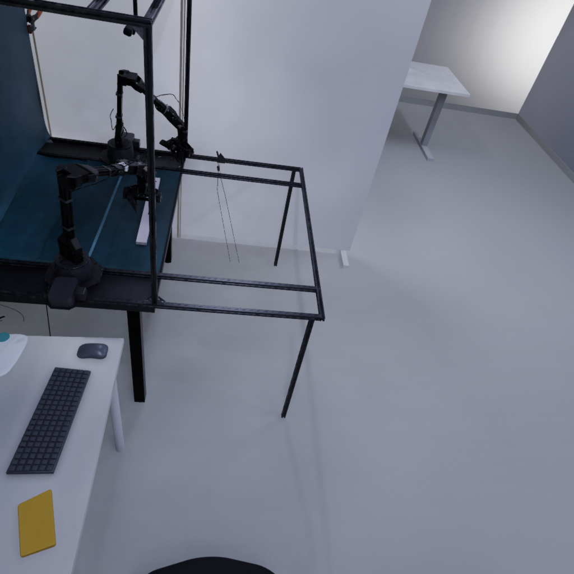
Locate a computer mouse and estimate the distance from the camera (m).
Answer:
[86,353], 1.660 m

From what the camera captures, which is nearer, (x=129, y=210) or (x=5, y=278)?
(x=5, y=278)

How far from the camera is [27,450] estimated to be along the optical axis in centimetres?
139.2

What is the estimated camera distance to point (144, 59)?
124.7 centimetres

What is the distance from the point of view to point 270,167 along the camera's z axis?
279.4 centimetres

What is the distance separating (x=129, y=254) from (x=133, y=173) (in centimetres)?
36.0

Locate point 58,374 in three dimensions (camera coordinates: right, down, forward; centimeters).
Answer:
(-75.4, 28.9, 159.3)

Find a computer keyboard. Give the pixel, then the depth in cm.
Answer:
[37, 456], 138.4 cm

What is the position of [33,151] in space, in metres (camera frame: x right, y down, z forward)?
(-1.278, -0.686, 2.441)

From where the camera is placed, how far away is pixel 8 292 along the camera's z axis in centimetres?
178.0

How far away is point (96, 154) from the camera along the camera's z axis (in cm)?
259.5

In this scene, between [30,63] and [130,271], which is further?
[30,63]

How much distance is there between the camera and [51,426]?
1455 mm

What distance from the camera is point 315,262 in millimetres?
2209

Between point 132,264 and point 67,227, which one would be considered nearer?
point 67,227

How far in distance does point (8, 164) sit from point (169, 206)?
2.359ft

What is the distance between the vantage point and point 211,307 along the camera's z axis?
1901mm

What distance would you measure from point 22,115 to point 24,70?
0.679 ft

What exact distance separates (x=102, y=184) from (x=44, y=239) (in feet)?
1.604
